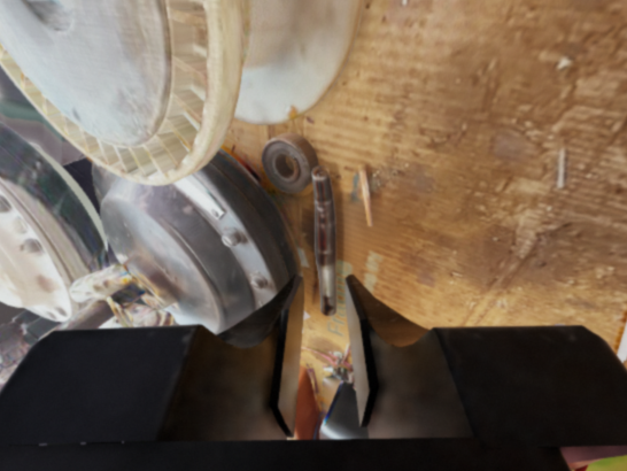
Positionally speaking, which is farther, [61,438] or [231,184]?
[231,184]

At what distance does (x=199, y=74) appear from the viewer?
0.07m

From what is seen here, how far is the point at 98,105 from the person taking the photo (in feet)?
0.31

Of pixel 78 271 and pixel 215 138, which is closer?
pixel 215 138

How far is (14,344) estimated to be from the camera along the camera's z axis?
12.05 inches

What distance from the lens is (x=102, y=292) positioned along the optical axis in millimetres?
176

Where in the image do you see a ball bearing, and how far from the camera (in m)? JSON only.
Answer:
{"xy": [301, 154], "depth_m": 0.157}

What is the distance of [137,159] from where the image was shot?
101 millimetres

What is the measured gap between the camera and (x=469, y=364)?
0.03 m

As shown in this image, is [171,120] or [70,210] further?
[70,210]

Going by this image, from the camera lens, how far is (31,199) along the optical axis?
16.6 cm

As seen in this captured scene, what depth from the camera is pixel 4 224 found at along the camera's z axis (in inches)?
6.75

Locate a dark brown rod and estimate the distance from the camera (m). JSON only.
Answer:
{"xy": [326, 211], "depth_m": 0.170}

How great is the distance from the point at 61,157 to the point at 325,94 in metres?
0.23

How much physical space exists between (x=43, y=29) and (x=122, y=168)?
46mm

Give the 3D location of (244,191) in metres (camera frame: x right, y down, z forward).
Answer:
(-0.040, -0.026, 0.160)

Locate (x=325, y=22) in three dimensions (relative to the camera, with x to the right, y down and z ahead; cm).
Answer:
(0.5, -9.2, 11.6)

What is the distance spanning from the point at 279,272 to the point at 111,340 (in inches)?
5.32

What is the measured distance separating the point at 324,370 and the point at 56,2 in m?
0.33
